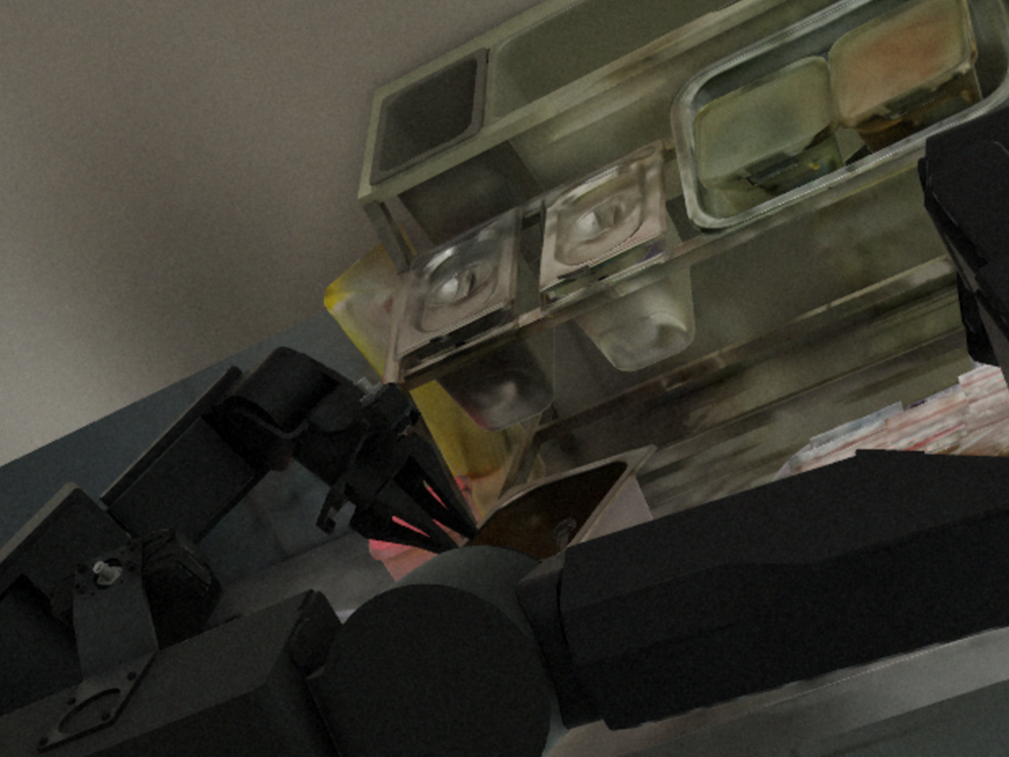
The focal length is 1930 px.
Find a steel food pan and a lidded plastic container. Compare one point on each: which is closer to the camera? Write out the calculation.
Steel food pan: pixel (489, 389), depth ~ 160.3 cm
Lidded plastic container: pixel (882, 61), depth ~ 143.8 cm
Comparison: 143.8 < 160.3
Closer to the camera: lidded plastic container
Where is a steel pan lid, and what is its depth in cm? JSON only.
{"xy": [576, 238], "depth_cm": 157.2}
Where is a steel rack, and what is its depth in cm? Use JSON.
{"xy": [576, 91], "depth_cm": 160.5}
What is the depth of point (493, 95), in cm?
168.4
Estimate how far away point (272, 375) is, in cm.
144.6
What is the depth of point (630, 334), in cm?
155.3
